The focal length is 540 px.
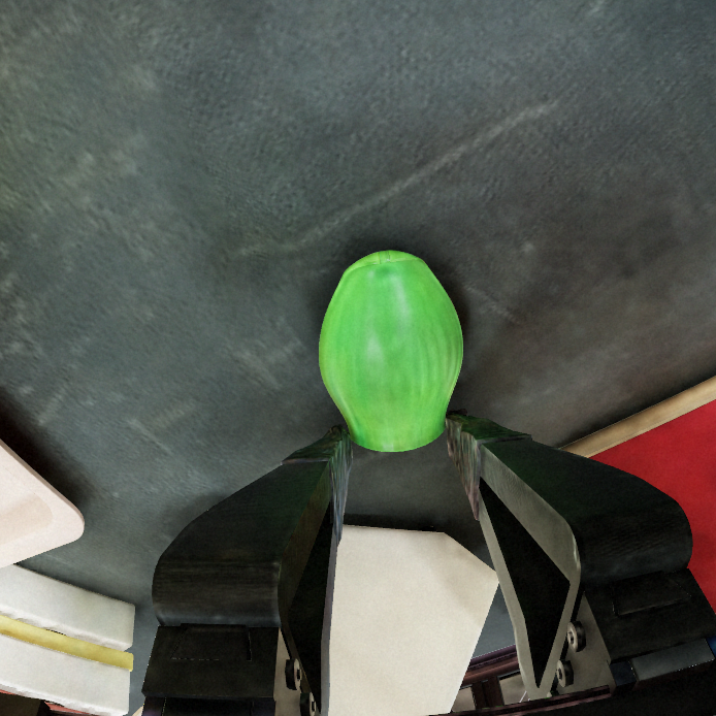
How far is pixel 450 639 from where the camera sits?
156mm

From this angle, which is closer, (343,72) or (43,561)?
(343,72)

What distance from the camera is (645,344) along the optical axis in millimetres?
143

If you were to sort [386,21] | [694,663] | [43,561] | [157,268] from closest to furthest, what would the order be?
[694,663]
[386,21]
[157,268]
[43,561]

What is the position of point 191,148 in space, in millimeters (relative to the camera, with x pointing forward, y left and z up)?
(96, 33, 41)

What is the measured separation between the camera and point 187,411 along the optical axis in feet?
0.469

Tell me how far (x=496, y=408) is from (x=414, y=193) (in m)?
0.074

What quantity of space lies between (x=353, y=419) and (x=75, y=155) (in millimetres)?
91

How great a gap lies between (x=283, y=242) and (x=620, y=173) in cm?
7.7

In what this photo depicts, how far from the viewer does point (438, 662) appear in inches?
5.84

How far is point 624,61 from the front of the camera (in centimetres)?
8.9

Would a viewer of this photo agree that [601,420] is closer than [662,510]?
No

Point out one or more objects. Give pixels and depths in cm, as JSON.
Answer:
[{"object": "white yellow toy food", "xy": [115, 655], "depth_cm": 20.1}, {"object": "green toy vegetable", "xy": [372, 384], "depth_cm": 12.1}]

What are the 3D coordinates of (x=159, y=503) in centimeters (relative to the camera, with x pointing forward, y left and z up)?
(17.0, 6.9, -4.8)

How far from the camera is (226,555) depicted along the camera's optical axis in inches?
2.91

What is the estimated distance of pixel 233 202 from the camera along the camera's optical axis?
10.5 centimetres

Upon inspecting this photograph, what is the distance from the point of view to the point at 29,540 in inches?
6.22

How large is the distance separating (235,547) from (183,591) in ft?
0.036
